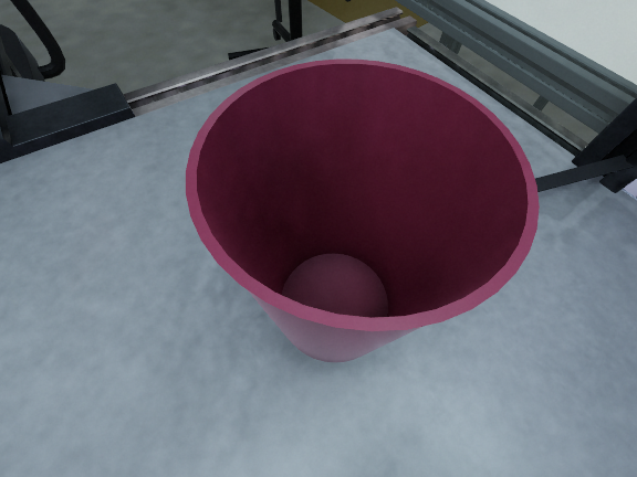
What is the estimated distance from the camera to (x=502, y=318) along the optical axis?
13.9 cm

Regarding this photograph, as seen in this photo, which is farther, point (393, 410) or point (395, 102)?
point (393, 410)

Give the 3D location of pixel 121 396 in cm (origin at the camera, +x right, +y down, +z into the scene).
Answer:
(-7.7, 6.2, 12.3)

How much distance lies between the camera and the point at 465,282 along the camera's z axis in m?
0.065

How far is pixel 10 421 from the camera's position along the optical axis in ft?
0.391

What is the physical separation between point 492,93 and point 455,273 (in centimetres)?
22.9

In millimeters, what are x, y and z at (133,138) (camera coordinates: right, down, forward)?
(-114, -62, 193)

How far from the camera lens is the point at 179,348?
0.132 m

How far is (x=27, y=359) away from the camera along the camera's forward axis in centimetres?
13.0

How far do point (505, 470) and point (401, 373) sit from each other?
0.048 meters

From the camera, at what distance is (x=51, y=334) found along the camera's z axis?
13.5 cm

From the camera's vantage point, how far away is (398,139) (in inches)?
3.55

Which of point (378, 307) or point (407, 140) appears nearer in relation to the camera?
point (407, 140)

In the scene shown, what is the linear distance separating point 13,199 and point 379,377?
20.9 centimetres

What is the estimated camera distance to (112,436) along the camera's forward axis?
0.383 feet

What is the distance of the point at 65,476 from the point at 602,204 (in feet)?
0.923

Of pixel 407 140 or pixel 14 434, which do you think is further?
pixel 14 434
